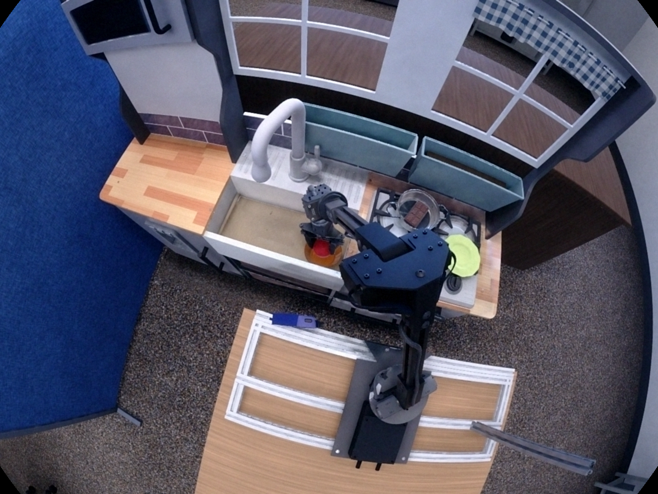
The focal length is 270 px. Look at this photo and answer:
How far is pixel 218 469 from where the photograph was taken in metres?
0.401

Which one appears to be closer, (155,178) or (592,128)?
(592,128)

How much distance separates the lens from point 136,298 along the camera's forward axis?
91.2cm

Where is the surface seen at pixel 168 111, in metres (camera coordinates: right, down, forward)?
(-0.403, -0.340, 0.545)

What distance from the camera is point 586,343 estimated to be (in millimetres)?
1055

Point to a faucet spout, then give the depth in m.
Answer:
[296,106], 0.398 m

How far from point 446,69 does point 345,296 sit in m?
0.724

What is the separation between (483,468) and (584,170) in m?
0.896

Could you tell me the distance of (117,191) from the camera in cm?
58.2

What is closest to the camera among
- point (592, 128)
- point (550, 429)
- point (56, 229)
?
point (592, 128)

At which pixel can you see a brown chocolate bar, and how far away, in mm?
[416,215], 563 mm

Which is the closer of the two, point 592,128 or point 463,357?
point 592,128

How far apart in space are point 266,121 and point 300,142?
141 mm

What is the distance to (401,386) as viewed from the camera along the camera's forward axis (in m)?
0.324

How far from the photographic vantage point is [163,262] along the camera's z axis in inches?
41.58

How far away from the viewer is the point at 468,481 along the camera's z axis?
41.2 cm

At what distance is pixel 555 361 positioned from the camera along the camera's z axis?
102.0cm

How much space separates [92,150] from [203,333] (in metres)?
0.782

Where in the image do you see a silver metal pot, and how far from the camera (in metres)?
(407, 198), 0.590 metres

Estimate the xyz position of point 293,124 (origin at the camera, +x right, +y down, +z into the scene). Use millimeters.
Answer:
(-64, -222, 459)
